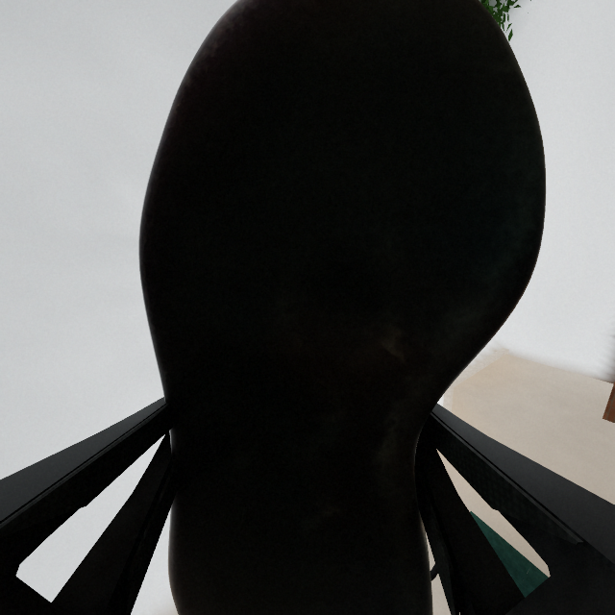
Please tell me the depth of the surface at (339, 492) as seen from the camera. Give it in inches.
Answer: about 2.8 inches
Give me the range from the camera to the surface at (165, 211). Give it in inches.
Answer: about 2.7 inches
Quick one: depth of the surface at (392, 167) in inches?
Answer: about 2.4 inches
